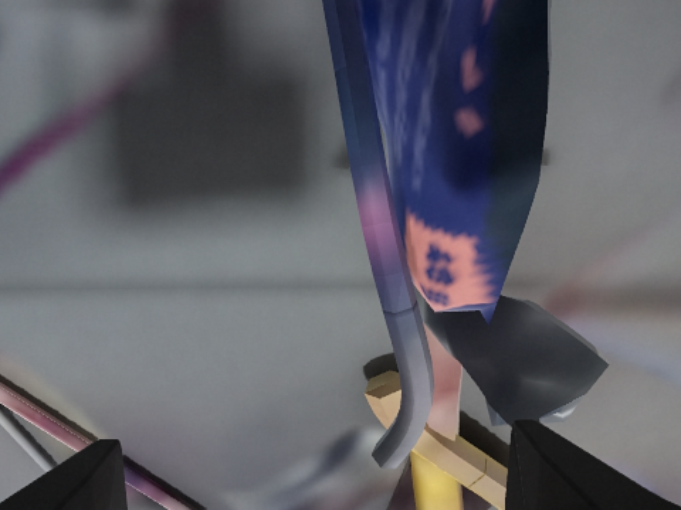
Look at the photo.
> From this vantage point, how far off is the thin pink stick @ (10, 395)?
0.243 m.
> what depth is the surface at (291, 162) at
0.220 m.
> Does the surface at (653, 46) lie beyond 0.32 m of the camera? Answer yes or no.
No.
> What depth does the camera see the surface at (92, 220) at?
0.222 m.
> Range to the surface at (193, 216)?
0.225 m.
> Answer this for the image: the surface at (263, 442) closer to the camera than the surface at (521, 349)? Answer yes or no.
No.
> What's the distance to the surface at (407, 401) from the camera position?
0.170 m.
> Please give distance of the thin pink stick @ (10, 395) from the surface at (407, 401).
0.113 m.
